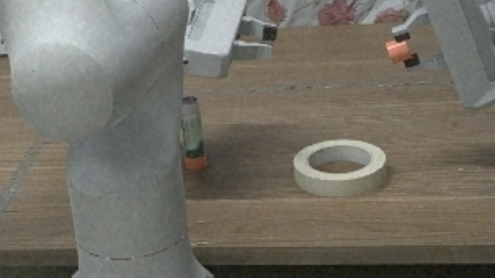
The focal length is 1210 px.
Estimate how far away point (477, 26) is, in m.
1.421
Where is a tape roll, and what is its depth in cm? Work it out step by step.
Position in the image: (366, 180)
Opposite edges: (294, 173), (385, 163)
Span in pixels = √((385 - 294)² + (173 - 163)²) = 92 px
Actual span ≈ 11.2 cm
Depth = focal length · actual span / span in pixels = 1210 · 11.2 / 92 = 147.3 cm
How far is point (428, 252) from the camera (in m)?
1.357
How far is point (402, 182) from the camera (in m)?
1.495
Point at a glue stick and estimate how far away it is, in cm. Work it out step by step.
Position in the image: (190, 144)
Opposite edges: (188, 96), (196, 169)
Span in pixels = √((196 - 188)² + (169 - 96)²) = 73 px
Actual span ≈ 9.9 cm
Depth = focal length · actual span / span in pixels = 1210 · 9.9 / 73 = 164.1 cm
